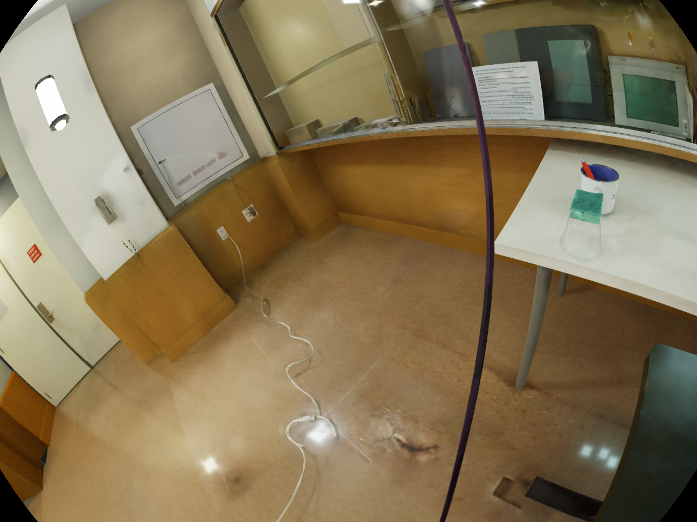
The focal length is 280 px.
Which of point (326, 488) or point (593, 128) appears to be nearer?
point (593, 128)

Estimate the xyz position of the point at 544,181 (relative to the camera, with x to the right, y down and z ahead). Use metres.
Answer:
(0.543, -0.221, 0.620)

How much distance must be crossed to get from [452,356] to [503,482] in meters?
0.617

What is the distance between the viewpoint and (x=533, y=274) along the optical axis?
4.303 ft

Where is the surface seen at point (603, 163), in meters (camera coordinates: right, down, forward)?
(0.794, -0.304, 0.575)

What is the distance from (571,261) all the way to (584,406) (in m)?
0.813

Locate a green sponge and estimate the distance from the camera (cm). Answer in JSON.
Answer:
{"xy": [585, 200], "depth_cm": 36.6}

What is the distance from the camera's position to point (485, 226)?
4.762ft

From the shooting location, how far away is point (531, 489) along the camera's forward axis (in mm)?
516

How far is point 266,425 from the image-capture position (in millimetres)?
1196

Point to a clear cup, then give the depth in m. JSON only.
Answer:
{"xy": [586, 244], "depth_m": 0.376}

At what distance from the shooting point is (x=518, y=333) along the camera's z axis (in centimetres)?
110.3

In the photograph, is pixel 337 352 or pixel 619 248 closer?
pixel 619 248

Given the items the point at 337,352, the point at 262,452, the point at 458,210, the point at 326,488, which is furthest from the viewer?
the point at 458,210

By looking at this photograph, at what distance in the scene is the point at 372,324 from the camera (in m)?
1.504

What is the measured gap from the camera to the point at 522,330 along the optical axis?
3.613ft

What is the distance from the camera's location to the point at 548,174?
0.640 metres

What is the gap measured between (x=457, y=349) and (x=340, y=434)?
650 mm

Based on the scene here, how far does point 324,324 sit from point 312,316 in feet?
0.442
